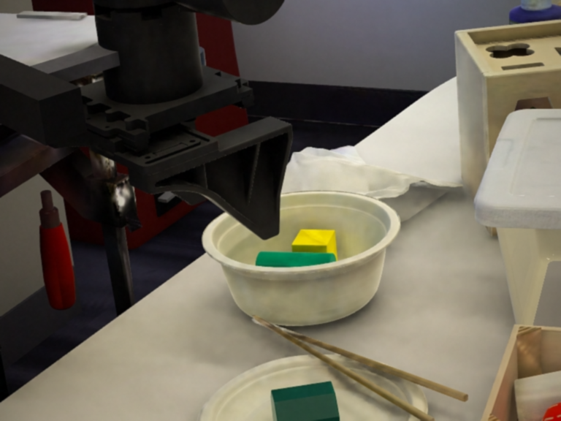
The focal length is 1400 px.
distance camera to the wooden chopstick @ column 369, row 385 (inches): 36.9
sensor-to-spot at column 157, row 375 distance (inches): 40.2
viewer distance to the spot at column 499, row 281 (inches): 43.7
